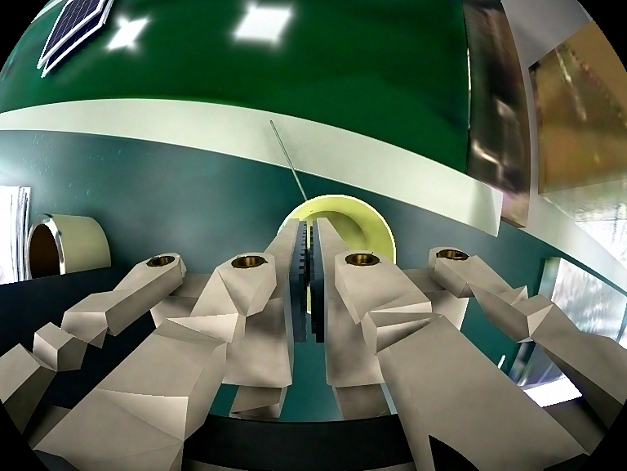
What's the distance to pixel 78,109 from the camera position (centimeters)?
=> Somewhere near 17.9cm.
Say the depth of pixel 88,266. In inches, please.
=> 5.9in from the camera.
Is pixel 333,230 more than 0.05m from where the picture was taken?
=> yes
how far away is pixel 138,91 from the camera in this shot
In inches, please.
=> Somewhere near 7.9in.
